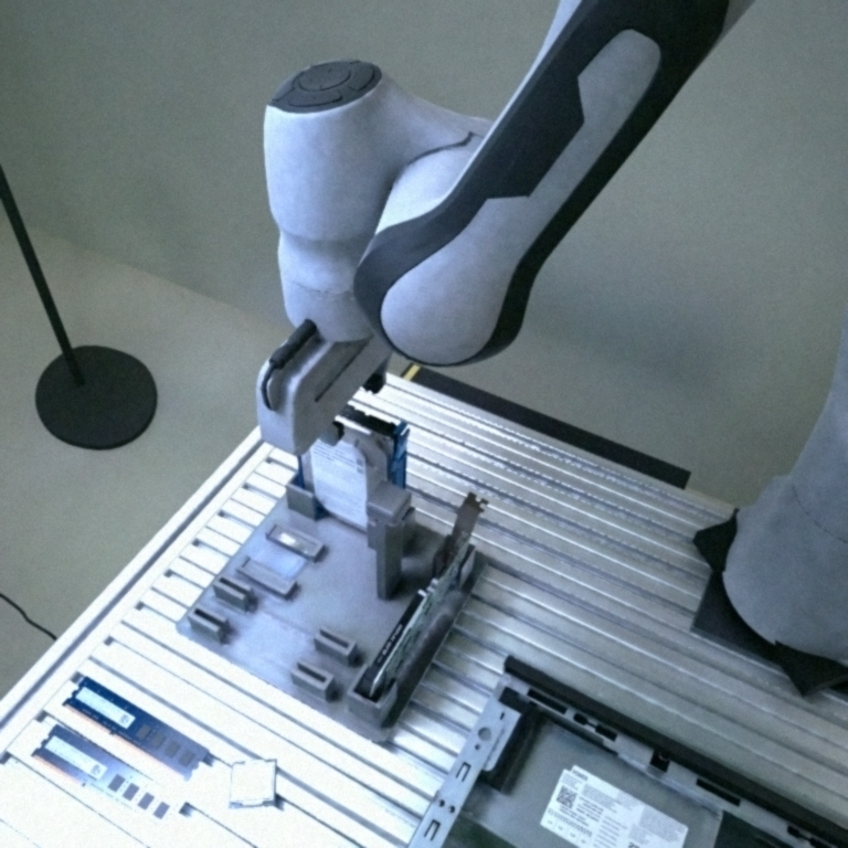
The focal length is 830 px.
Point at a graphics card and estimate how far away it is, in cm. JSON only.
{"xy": [465, 518], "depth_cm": 71.4}
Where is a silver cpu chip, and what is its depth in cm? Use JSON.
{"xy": [243, 788], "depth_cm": 65.5}
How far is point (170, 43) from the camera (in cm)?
180.1
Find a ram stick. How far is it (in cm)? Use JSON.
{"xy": [118, 783], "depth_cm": 65.7}
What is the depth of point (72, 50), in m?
1.962
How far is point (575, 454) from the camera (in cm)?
90.6
